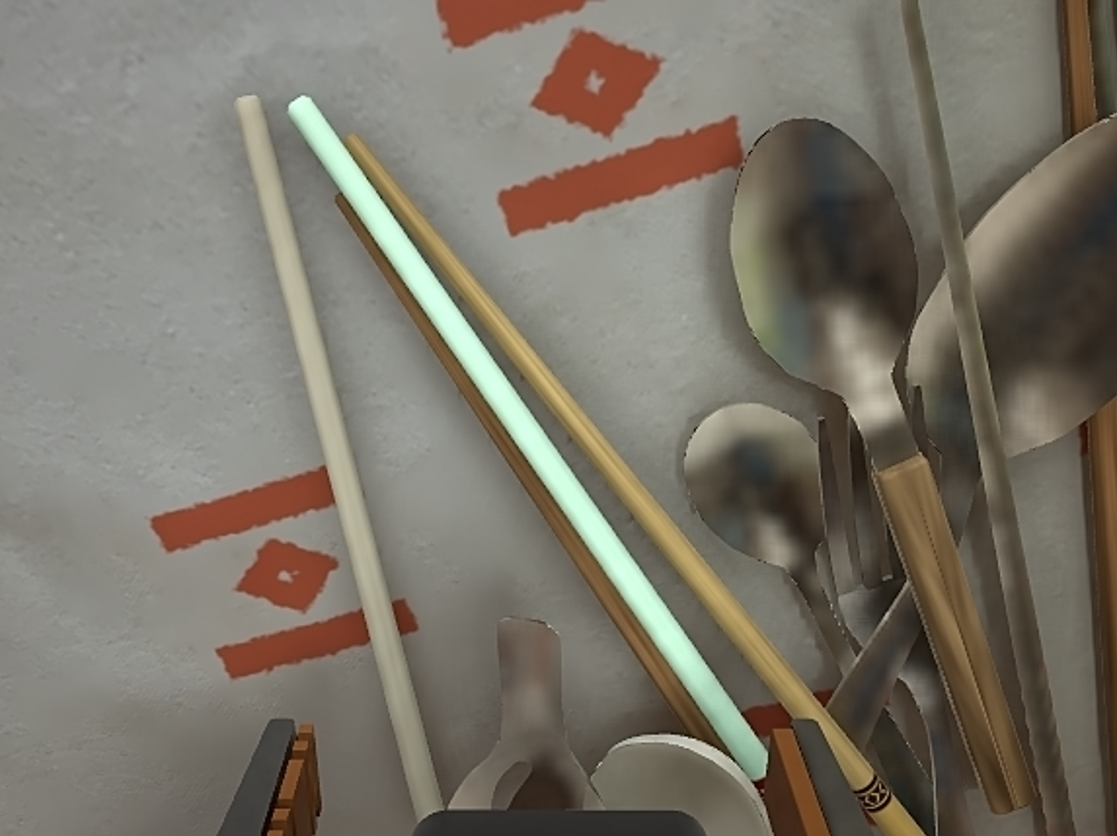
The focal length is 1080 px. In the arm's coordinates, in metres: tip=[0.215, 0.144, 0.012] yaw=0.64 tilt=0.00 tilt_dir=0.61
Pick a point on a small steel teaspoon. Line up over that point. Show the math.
Small steel teaspoon: at (772, 501)
Going straight down, the gripper lands at: (540, 673)
Gap right in the image ≈ 0.045 m
Gap up in the image ≈ 0.017 m
Image right, in the arm's axes = (cos(yaw), sin(yaw)) = (cos(0.64), sin(0.64)) = (0.802, 0.597)
Image up, in the arm's axes = (-sin(yaw), cos(yaw)) = (-0.597, 0.802)
Move = gap right * image right + gap up * image up = 0.045 * (0.802, 0.597) + 0.017 * (-0.597, 0.802) = (0.026, 0.040) m
Target = tip + move = (0.215, 0.144) + (0.026, 0.040) = (0.241, 0.184) m
Length of the move = sqrt(0.026^2 + 0.040^2) = 0.048 m
Lined up before the move (within 0.02 m)? 0.048 >= 0.02, so no
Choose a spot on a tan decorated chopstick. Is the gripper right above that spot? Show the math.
Tan decorated chopstick: at (574, 419)
Going straight down, the gripper lands at: (540, 673)
Gap right in the image ≈ 0.007 m
Gap up in the image ≈ 0.037 m
Image right, in the arm's axes = (cos(yaw), sin(yaw)) = (cos(0.64), sin(0.64)) = (0.802, 0.597)
Image up, in the arm's axes = (-sin(yaw), cos(yaw)) = (-0.597, 0.802)
Move = gap right * image right + gap up * image up = 0.007 * (0.802, 0.597) + 0.037 * (-0.597, 0.802) = (-0.016, 0.034) m
Target = tip + move = (0.215, 0.144) + (-0.016, 0.034) = (0.199, 0.178) m
Length of the move = sqrt((-0.016)^2 + 0.034^2) = 0.038 m
Lined up (within 0.02 m)? 0.038 >= 0.02, so no
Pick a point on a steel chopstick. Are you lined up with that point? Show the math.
Steel chopstick: at (1010, 556)
Going straight down, the gripper lands at: (540, 673)
Gap right in the image ≈ 0.088 m
Gap up in the image ≈ 0.012 m
Image right, in the arm's axes = (cos(yaw), sin(yaw)) = (cos(0.64), sin(0.64)) = (0.802, 0.597)
Image up, in the arm's axes = (-sin(yaw), cos(yaw)) = (-0.597, 0.802)
Move = gap right * image right + gap up * image up = 0.088 * (0.802, 0.597) + 0.012 * (-0.597, 0.802) = (0.063, 0.062) m
Target = tip + move = (0.215, 0.144) + (0.063, 0.062) = (0.278, 0.206) m
Length of the move = sqrt(0.063^2 + 0.062^2) = 0.088 m
Lined up (within 0.02 m)? 0.088 >= 0.02, so no
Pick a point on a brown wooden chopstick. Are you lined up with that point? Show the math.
Brown wooden chopstick: at (689, 722)
Going straight down, the gripper lands at: (540, 673)
Gap right in the image ≈ 0.031 m
Gap up in the image ≈ -0.025 m
Image right, in the arm's axes = (cos(yaw), sin(yaw)) = (cos(0.64), sin(0.64)) = (0.802, 0.597)
Image up, in the arm's axes = (-sin(yaw), cos(yaw)) = (-0.597, 0.802)
Move = gap right * image right + gap up * image up = 0.031 * (0.802, 0.597) + (-0.025) * (-0.597, 0.802) = (0.040, -0.002) m
Target = tip + move = (0.215, 0.144) + (0.040, -0.002) = (0.255, 0.142) m
Length of the move = sqrt(0.040^2 + (-0.002)^2) = 0.040 m
Lined up (within 0.02 m)? 0.040 >= 0.02, so no
